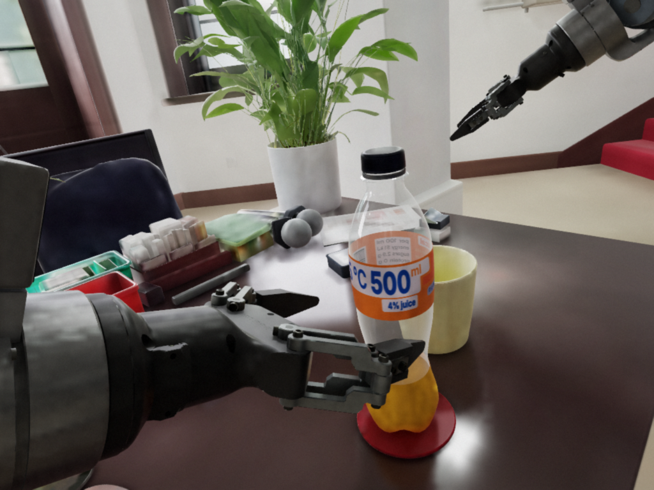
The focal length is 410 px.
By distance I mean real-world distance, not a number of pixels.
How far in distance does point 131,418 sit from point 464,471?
271 millimetres

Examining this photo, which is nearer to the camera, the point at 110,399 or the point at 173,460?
the point at 110,399

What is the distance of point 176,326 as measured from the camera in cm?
19.2

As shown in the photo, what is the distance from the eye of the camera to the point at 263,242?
0.790m

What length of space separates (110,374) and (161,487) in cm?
25.5

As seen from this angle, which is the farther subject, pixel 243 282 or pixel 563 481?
pixel 243 282

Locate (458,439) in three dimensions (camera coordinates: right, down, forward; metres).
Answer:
(0.112, 0.166, 0.352)

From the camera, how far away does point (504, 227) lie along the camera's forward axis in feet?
2.457

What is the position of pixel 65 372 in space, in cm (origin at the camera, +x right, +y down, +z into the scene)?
(-9.0, 4.4, 14.3)

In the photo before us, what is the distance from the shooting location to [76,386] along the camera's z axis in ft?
0.473

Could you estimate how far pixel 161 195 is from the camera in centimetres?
115.4

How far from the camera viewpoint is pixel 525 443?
341mm

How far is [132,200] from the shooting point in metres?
1.090

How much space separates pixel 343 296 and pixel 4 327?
1.571 ft

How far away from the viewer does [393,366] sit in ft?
0.748

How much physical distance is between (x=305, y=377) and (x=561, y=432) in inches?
10.41

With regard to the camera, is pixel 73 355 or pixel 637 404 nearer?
pixel 73 355
